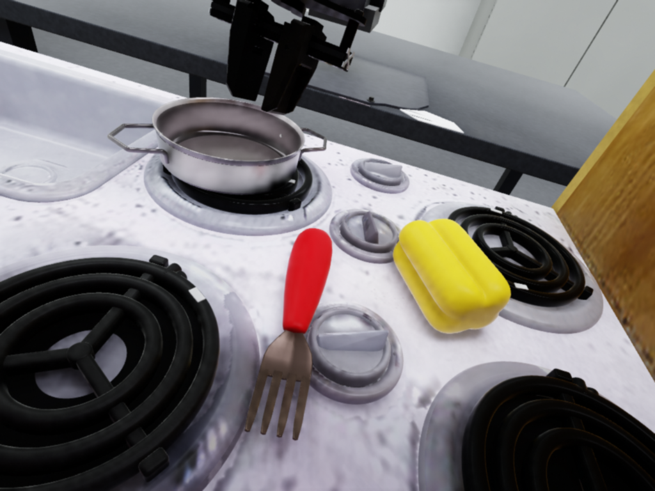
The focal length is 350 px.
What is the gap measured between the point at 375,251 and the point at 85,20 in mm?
546

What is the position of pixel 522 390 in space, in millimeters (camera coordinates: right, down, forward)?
(89, 66, 161)

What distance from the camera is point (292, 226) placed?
0.23m

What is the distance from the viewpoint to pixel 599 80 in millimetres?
1607

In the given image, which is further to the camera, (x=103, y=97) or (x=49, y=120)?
(x=49, y=120)

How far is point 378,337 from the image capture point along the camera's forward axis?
16.6 cm

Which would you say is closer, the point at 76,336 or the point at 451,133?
the point at 76,336

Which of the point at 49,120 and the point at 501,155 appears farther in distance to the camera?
the point at 501,155

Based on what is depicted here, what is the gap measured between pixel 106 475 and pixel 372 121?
1.531 feet

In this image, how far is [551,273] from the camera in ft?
0.81

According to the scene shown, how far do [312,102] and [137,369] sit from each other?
0.43m

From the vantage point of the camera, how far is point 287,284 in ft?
0.59

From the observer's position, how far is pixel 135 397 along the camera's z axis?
0.13 m

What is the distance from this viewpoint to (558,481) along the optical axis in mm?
144

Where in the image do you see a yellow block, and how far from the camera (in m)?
[462,272], 0.179 m

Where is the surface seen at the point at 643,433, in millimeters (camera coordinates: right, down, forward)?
(140, 83, 157)

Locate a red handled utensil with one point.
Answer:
(276,364)

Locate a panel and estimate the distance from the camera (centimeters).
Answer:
[618,127], 29.8 centimeters

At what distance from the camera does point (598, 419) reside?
15.6 centimetres

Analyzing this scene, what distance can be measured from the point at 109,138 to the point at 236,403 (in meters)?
0.18

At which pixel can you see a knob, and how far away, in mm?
(391, 173), 314 mm

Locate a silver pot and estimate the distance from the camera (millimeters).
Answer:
[197, 140], 271 millimeters
